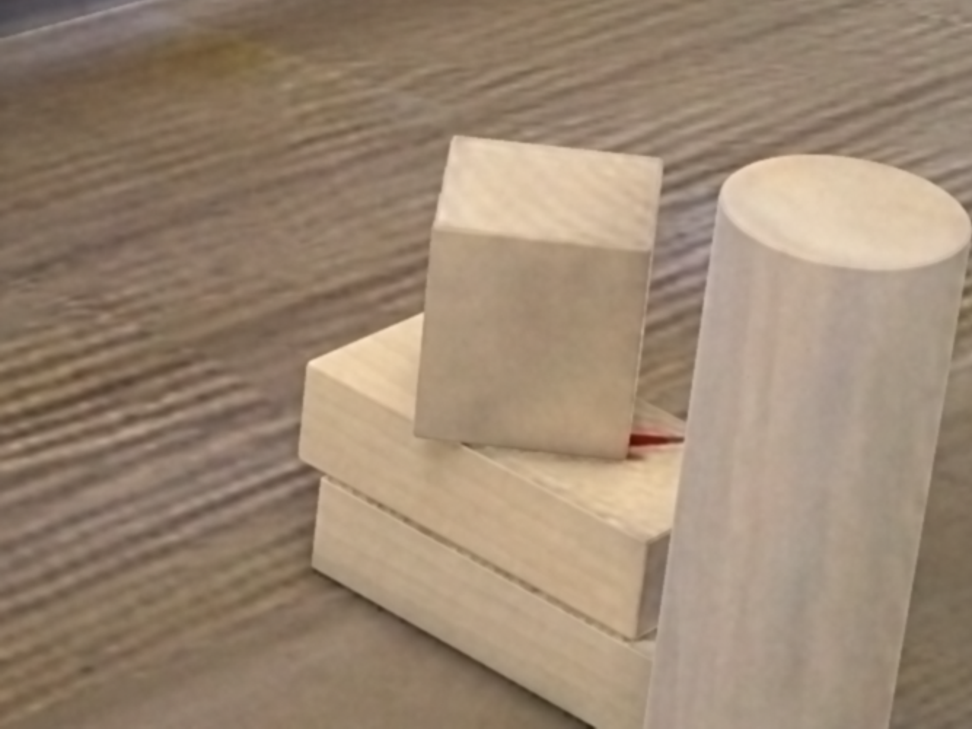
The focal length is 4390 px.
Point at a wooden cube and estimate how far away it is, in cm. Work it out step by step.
Pixel: (491, 322)
Opposite edges: (519, 448), (553, 146)
Size in pixels = √((553 − 519)² + (448 − 146)²) = 304 px
Real size ≈ 4.1 cm
Depth = focal length × real size / size in pixels = 4390 × 4.1 / 304 = 59.2 cm
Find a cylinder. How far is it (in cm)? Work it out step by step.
Pixel: (810, 506)
Opposite edges: (685, 434), (932, 469)
Size in pixels = √((932 − 685)² + (469 − 434)²) = 249 px
Real size ≈ 3.0 cm
Depth = focal length × real size / size in pixels = 4390 × 3.0 / 249 = 52.9 cm
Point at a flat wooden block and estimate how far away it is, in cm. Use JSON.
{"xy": [503, 629], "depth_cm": 57.9}
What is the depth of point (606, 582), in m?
0.565
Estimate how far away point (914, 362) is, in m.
0.507
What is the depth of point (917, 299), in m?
0.503
